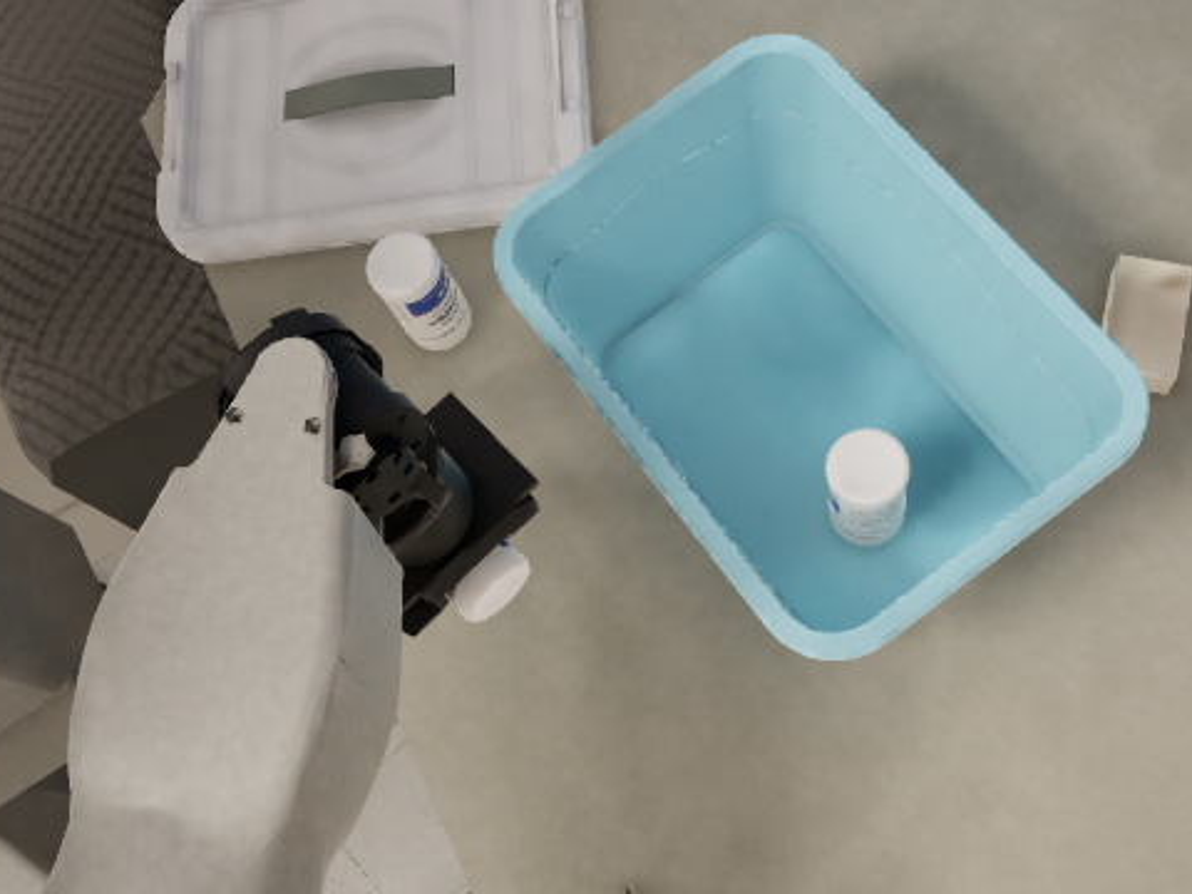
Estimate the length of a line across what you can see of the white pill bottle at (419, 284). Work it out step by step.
True size ≈ 4.2 cm
Opposite edges: (390, 307), (444, 266)
Size in the image = √((444 - 390)² + (307 - 266)²) = 68 px
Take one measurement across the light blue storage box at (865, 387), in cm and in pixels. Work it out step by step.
True size ≈ 30.5 cm
Opposite edges: (648, 108), (999, 558)
Size in the image = √((999 - 648)² + (558 - 108)²) = 571 px
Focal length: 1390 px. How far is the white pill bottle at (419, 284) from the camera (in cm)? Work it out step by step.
Distance = focal length × true size / size in the image = 1390 × 4.2 / 68 = 85.9 cm
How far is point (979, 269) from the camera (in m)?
0.72
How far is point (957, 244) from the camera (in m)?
0.73
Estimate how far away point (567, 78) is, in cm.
95.6
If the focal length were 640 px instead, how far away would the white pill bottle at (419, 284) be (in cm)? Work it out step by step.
Distance = focal length × true size / size in the image = 640 × 4.2 / 68 = 39.5 cm
